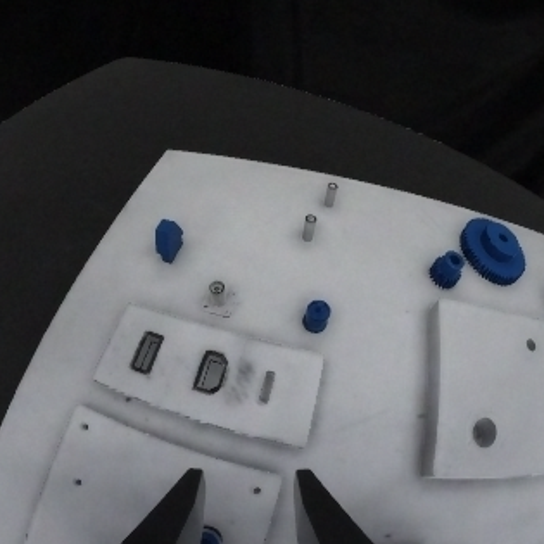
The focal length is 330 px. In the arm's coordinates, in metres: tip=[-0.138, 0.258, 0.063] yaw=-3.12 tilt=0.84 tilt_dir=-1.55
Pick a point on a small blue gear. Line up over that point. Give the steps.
Small blue gear: pixel (444, 278)
Spot straight below the gripper: (250, 477)
Gap right in the image ≈ 0.127 m
Gap up in the image ≈ 0.108 m
Image right, in the arm's axes = (cos(yaw), sin(yaw)) = (cos(-3.12), sin(-3.12)) = (-1.000, -0.022)
Image up, in the arm's axes = (-sin(yaw), cos(yaw)) = (0.022, -1.000)
Move = gap right · image right + gap up · image up = 0.127 · (-1.000, -0.022) + 0.108 · (0.022, -1.000) = (-0.125, -0.111) m
New position = tip + move = (-0.138, 0.258) + (-0.125, -0.111) = (-0.263, 0.147) m
Distance to move = √((-0.125)² + (-0.111)²) = 0.167 m
Lined up before moving (within 0.02 m)? 0.167 ≥ 0.02, so no
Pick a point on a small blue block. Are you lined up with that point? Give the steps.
Small blue block: pixel (170, 232)
Spot straight below the gripper: (250, 477)
Gap right in the image ≈ -0.049 m
Gap up in the image ≈ 0.132 m
Image right, in the arm's axes = (cos(yaw), sin(yaw)) = (cos(-3.12), sin(-3.12)) = (-1.000, -0.022)
Image up, in the arm's axes = (-sin(yaw), cos(yaw)) = (0.022, -1.000)
Move = gap right · image right + gap up · image up = -0.049 · (-1.000, -0.022) + 0.132 · (0.022, -1.000) = (0.052, -0.131) m
New position = tip + move = (-0.138, 0.258) + (0.052, -0.131) = (-0.086, 0.127) m
Distance to move = √(0.052² + (-0.131)²) = 0.141 m
Lined up (within 0.02 m)? 0.141 ≥ 0.02, so no
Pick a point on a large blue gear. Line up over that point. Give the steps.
Large blue gear: pixel (503, 258)
Spot straight below the gripper: (250, 477)
Gap right in the image ≈ 0.187 m
Gap up in the image ≈ 0.121 m
Image right, in the arm's axes = (cos(yaw), sin(yaw)) = (cos(-3.12), sin(-3.12)) = (-1.000, -0.022)
Image up, in the arm's axes = (-sin(yaw), cos(yaw)) = (0.022, -1.000)
Move = gap right · image right + gap up · image up = 0.187 · (-1.000, -0.022) + 0.121 · (0.022, -1.000) = (-0.184, -0.125) m
New position = tip + move = (-0.138, 0.258) + (-0.184, -0.125) = (-0.322, 0.133) m
Distance to move = √((-0.184)² + (-0.125)²) = 0.222 m
Lined up before moving (within 0.02 m)? 0.222 ≥ 0.02, so no
